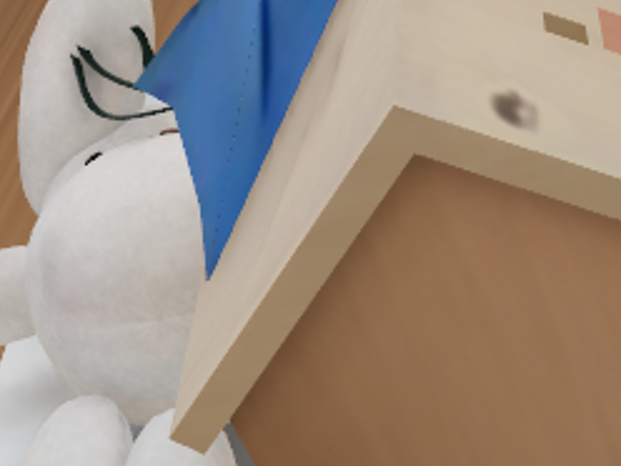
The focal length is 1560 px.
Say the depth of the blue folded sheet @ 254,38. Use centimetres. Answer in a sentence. The blue folded sheet @ 254,38 appears at a camera distance of 60.3 cm.
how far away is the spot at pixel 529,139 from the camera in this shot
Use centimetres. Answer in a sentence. The spot at pixel 529,139 appears at a camera distance of 47.2 cm.
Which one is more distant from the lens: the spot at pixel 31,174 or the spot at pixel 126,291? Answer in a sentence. As for the spot at pixel 31,174 and the spot at pixel 126,291, the farther away is the spot at pixel 31,174.
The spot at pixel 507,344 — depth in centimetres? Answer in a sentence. The distance between the lens and the spot at pixel 507,344 is 53.0 cm.
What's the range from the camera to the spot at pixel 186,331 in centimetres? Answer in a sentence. Measured from the camera, the spot at pixel 186,331 is 70.5 cm away.
